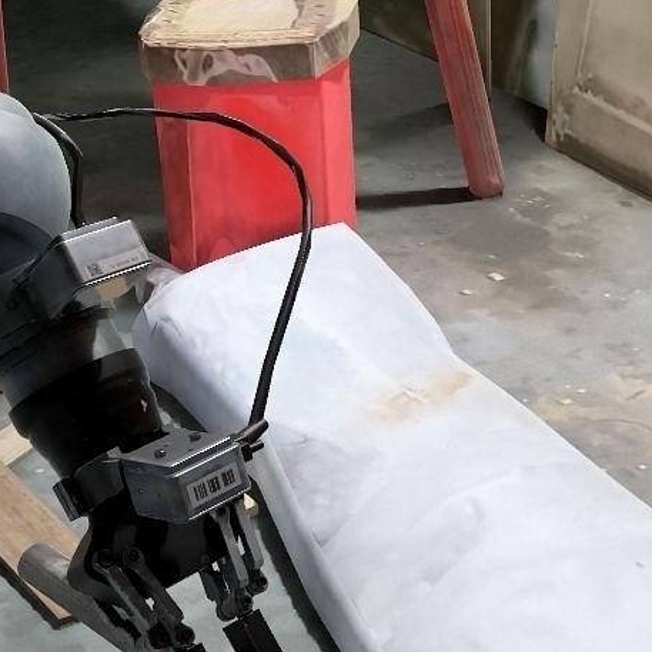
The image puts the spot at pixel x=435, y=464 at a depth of 96.3 cm.
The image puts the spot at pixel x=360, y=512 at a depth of 94.9 cm.
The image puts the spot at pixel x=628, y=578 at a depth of 86.3 cm.
